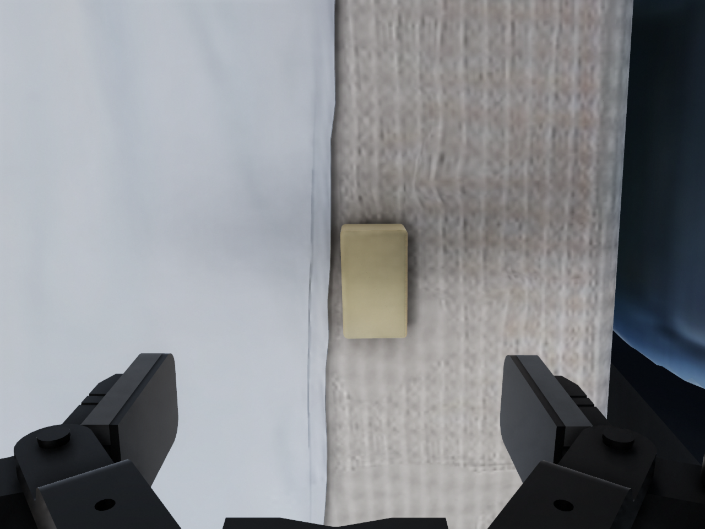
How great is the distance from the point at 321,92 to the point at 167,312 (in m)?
0.105

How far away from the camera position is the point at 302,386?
256 millimetres

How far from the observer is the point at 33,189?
0.789 feet

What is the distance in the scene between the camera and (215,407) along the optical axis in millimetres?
261

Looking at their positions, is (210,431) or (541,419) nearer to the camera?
(541,419)

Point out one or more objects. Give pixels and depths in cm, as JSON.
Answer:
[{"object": "yellow block", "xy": [369, 288], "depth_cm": 23.5}]

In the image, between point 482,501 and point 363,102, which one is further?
point 482,501

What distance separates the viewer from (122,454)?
0.115 metres

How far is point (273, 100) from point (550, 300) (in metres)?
0.130

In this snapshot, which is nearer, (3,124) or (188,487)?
(3,124)

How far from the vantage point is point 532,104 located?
0.228 meters

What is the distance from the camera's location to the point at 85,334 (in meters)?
0.255

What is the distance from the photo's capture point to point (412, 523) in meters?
0.088

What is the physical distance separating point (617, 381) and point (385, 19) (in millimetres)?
454

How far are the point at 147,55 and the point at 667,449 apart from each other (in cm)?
44.4

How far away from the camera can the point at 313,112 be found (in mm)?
228

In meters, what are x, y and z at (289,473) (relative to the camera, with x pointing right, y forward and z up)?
(-0.026, 0.266, -0.088)

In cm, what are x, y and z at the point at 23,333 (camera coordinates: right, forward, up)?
(-13.3, 25.6, -2.8)
